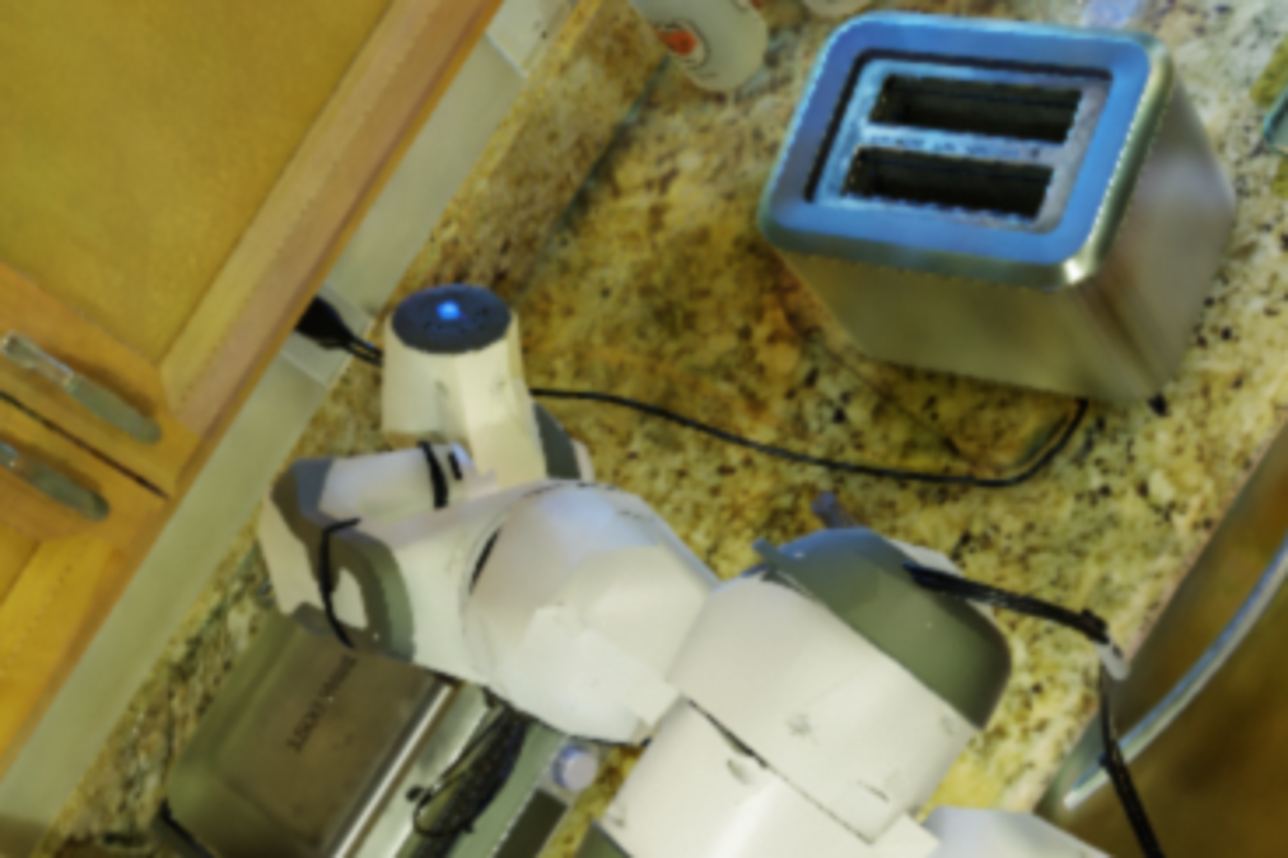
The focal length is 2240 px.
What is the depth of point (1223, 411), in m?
1.542
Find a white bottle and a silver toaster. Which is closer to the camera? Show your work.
White bottle: pixel (726, 33), depth ≈ 176.5 cm
Silver toaster: pixel (1048, 166), depth ≈ 144.6 cm
Compare the depths: 144.6 < 176.5
Closer: silver toaster
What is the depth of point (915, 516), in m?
1.633
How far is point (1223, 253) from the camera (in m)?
1.576
